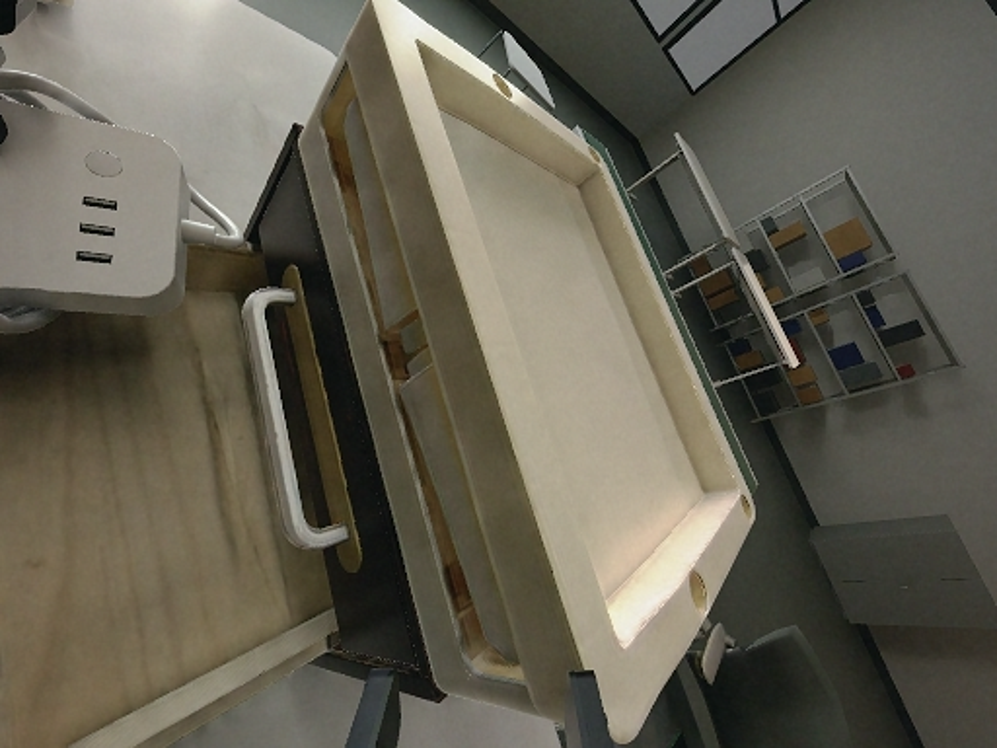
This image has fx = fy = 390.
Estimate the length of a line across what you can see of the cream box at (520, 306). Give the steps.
Physical size ~ 34.2 cm
Edge pixels: (454, 43), (631, 739)
Size in the image = sqrt((631 - 454)**2 + (739 - 43)**2) = 718 px
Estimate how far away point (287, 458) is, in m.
0.240
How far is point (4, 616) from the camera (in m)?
0.231
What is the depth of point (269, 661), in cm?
26.1
